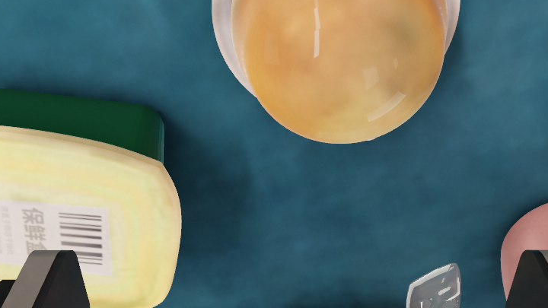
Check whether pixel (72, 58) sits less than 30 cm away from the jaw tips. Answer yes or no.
Yes.

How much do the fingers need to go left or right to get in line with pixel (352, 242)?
3.0 cm to the right.

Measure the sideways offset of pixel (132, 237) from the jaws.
5.5 cm to the left.

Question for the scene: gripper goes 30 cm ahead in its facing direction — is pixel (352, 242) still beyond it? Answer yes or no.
No.

